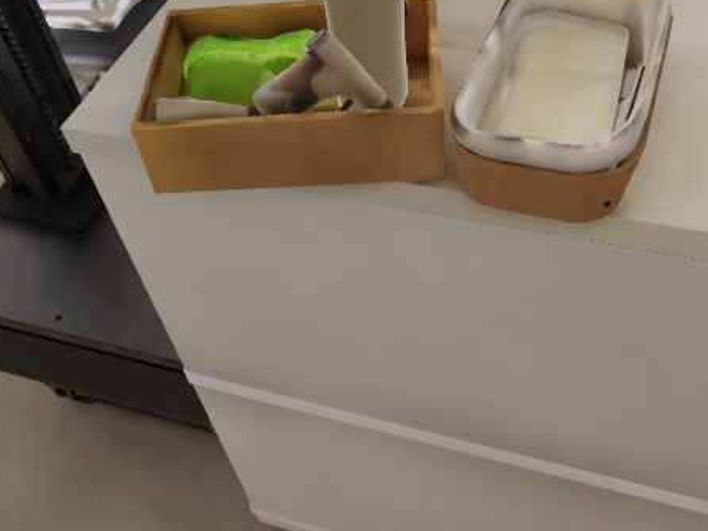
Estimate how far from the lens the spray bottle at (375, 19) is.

It's roughly 0.585 metres from the lens.

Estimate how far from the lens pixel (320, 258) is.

It's roughly 0.736 metres from the lens.

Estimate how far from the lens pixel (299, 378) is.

It's roughly 0.928 metres from the lens.

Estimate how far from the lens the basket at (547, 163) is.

It's roughly 0.532 metres from the lens.

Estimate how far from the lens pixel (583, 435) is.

It's roughly 0.818 metres from the lens.

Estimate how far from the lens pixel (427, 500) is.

It's roughly 1.068 metres from the lens.

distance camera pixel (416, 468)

Around 1.007 metres.

